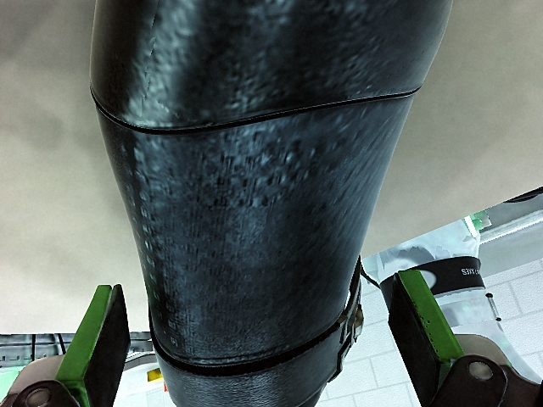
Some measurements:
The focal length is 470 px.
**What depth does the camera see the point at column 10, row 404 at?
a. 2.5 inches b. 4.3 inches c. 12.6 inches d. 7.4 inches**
b.

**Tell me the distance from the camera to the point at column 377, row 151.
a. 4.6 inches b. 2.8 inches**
a.

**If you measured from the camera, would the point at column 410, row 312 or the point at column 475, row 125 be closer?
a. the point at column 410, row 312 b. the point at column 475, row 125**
a.

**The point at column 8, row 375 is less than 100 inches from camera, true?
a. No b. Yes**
b.

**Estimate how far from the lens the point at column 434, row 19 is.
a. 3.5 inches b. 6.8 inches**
a.

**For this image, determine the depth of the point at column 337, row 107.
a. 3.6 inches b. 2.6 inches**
a.

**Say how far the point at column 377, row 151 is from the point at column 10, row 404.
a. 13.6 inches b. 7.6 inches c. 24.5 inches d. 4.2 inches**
d.

